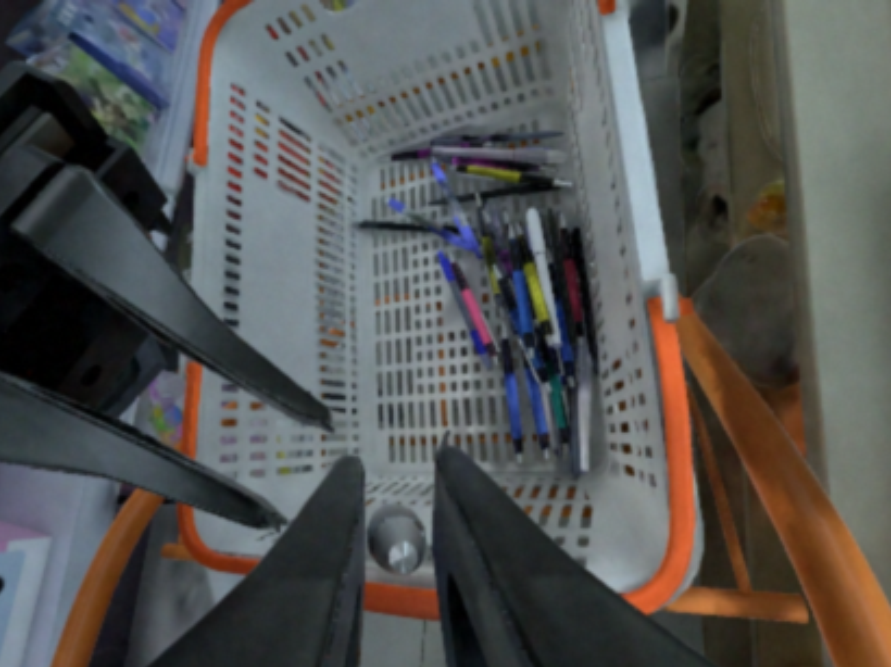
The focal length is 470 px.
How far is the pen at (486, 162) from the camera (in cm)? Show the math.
True size: about 14.2 cm
Opposite edges: (435, 157), (558, 170)
Size in the image = sqrt((558 - 435)^2 + (170 - 157)^2) = 124 px
Distance = focal length * true size / size in the image = 470 * 14.2 / 124 = 53.8 cm
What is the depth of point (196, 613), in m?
1.170
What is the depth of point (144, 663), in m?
1.203
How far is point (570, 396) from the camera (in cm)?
44.2
